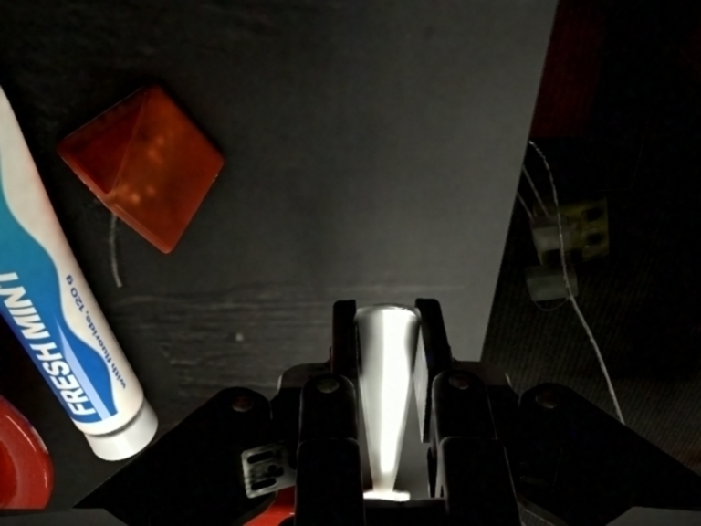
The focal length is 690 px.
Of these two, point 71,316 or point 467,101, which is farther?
point 71,316

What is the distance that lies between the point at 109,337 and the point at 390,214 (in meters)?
0.132

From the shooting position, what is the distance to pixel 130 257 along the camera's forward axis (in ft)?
0.945

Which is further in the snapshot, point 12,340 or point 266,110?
point 12,340

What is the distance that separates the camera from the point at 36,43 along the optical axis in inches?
8.90

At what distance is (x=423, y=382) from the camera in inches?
6.61

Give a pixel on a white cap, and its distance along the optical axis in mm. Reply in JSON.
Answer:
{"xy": [123, 448], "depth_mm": 320}

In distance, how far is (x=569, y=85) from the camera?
1033 millimetres

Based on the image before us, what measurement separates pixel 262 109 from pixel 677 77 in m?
0.968

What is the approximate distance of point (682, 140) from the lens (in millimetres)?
1101

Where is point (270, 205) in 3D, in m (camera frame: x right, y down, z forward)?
(-0.032, -0.023, 0.272)

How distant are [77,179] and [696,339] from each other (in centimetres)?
143.0

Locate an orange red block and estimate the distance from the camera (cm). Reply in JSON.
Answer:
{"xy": [123, 151], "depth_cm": 23.3}

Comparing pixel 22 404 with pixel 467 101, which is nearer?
pixel 467 101

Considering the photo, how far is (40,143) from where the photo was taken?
0.251m

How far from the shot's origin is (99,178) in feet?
0.767

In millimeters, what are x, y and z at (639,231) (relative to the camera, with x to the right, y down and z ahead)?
(515, -56, 1225)

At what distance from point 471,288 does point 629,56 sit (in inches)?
31.24

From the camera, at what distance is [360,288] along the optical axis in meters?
0.303
